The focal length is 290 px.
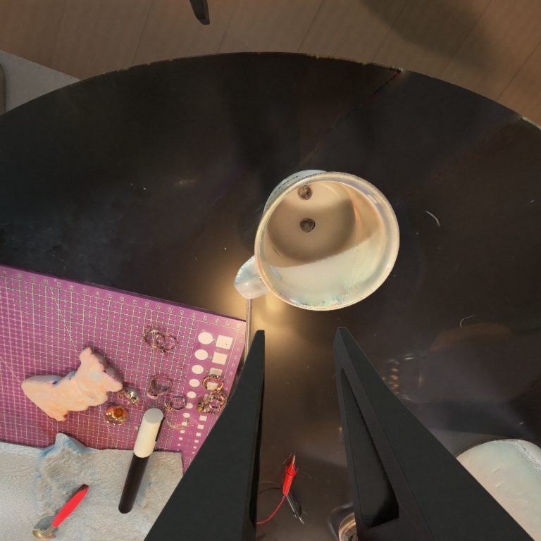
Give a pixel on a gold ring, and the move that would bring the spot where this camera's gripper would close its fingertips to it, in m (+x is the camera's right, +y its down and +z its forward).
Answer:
[117, 415], offset (-0.160, 0.113, 0.160)

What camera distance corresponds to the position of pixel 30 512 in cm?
34.6

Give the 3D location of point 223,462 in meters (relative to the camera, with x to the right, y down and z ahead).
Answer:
(-0.011, 0.045, 0.068)

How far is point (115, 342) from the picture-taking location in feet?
0.852

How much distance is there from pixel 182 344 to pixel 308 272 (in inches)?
5.35

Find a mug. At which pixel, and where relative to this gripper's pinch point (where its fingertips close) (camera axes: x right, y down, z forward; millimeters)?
(338, 241), offset (41, -50, 104)

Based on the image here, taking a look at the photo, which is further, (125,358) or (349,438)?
(125,358)

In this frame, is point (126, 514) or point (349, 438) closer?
point (349, 438)

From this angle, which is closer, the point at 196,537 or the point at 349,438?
the point at 196,537

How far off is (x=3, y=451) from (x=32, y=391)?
0.351 ft

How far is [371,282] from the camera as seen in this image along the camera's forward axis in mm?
168

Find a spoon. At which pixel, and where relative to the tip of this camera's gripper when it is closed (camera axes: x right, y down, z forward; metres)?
(72, 501), offset (-0.237, 0.233, 0.206)

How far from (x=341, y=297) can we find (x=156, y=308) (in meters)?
0.159

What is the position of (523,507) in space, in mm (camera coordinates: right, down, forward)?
(239, 224, 274)

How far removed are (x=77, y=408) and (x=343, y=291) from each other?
0.269m

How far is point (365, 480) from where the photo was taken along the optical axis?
0.318ft

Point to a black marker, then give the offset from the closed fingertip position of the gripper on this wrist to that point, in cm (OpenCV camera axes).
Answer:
(125, 507), offset (-17.1, 23.0, 19.4)

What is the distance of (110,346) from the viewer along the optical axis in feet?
0.857

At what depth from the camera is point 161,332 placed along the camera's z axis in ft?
0.829

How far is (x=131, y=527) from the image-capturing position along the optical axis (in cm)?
35.6

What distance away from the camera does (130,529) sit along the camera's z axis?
14.05 inches
